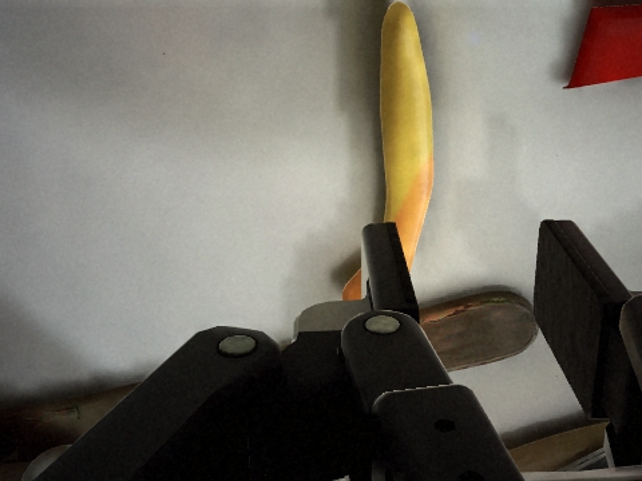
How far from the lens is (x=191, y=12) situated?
204 millimetres

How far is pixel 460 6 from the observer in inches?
7.75

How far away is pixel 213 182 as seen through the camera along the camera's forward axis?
23.9cm

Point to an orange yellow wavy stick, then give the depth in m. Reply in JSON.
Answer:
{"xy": [413, 167], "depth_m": 0.218}

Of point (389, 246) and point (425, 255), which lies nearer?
point (389, 246)

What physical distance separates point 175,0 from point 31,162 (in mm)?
69

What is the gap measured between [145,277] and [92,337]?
37 millimetres

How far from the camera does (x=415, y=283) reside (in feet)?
0.853

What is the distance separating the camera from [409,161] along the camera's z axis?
217 mm

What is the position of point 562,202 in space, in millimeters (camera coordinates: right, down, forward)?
(67, -11, 234)

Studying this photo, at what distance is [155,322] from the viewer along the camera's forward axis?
0.281 m

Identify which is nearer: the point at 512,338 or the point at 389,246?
the point at 389,246

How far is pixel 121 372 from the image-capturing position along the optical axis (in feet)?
0.987

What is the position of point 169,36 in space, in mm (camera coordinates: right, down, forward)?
(-37, -50, 209)

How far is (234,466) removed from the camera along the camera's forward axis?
116 millimetres

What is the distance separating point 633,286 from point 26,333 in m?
0.197

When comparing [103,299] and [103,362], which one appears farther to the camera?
[103,362]

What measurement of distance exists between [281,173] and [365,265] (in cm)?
8.8
